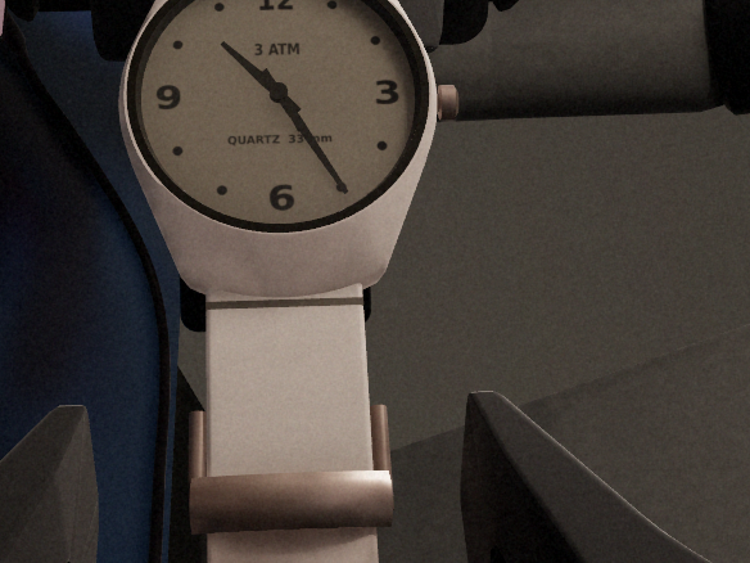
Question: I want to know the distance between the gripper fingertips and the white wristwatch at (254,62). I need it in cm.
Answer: 4.0cm.

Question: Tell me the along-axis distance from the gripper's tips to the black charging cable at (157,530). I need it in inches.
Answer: 8.9in.

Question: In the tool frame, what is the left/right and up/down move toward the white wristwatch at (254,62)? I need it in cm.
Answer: 0.2cm to the left, 3.0cm up.

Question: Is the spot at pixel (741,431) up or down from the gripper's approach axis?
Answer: Down.

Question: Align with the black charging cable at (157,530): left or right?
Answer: Left.

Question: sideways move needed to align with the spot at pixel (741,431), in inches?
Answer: 7.2in to the right.

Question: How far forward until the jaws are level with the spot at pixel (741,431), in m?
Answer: 0.257m.

